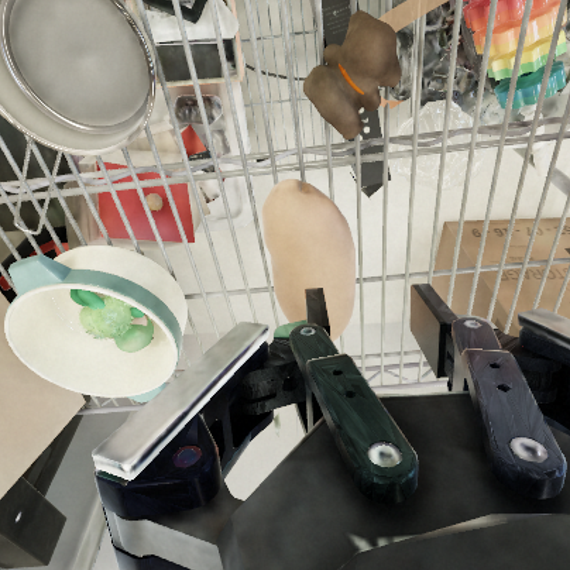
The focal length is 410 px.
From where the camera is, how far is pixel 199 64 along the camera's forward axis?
1.865ft

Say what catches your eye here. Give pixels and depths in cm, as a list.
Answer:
- silver metal bowl (59, 88): 25.0 cm

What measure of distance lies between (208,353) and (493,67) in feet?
2.235

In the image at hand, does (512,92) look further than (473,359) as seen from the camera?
Yes

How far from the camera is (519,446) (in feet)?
0.238

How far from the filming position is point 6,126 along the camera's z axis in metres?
0.646

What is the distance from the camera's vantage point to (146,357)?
1.260 feet

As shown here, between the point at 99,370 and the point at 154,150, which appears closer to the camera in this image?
the point at 154,150

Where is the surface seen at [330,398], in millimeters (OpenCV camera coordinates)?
(10, 25, 90)

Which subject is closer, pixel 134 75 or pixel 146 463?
pixel 146 463

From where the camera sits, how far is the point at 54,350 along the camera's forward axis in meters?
0.356

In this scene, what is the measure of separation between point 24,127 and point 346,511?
10.67 inches

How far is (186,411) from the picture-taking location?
0.091m

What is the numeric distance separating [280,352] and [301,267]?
0.149m

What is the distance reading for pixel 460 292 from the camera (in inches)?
41.74

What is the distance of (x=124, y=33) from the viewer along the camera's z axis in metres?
0.230

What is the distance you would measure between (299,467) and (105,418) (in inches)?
50.09

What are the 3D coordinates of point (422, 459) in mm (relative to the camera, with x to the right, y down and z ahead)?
(27, 34, 80)
